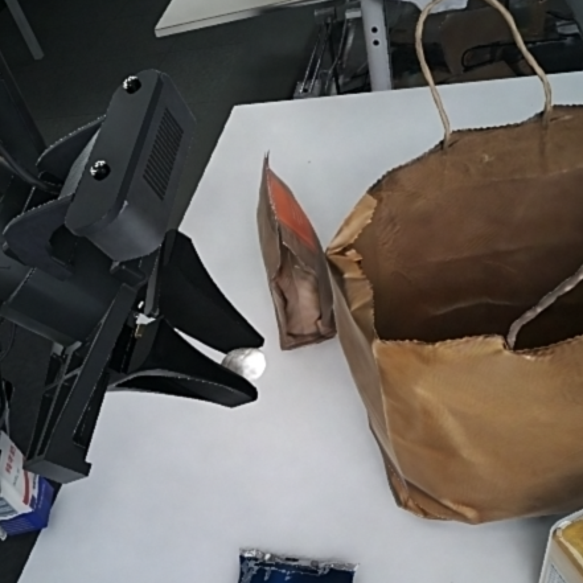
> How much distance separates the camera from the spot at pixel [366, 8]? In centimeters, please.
143.3 cm.
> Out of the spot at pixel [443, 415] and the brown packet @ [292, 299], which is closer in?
The spot at pixel [443, 415].
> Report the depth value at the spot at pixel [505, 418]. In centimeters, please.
36.9 cm.
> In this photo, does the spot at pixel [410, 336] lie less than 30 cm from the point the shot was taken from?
No.
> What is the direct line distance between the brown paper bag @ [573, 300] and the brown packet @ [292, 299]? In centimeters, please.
25.0 cm.
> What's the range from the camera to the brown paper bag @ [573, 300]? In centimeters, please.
55.6 cm.
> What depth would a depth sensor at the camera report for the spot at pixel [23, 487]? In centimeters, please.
55.3 cm.
